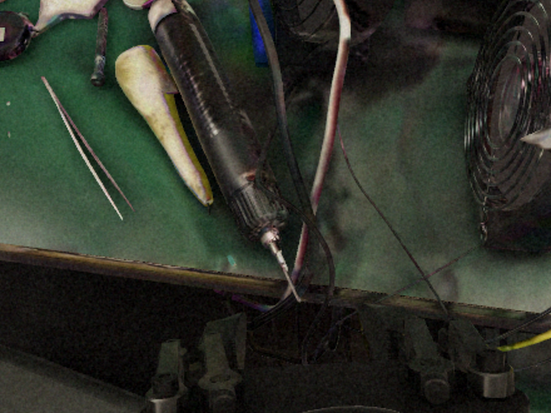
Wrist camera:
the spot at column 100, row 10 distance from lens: 15.3 inches
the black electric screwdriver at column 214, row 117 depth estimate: 11.9 inches
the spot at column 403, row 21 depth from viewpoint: 14.8 inches
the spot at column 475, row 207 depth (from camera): 12.3 inches
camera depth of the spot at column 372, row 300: 11.4 inches
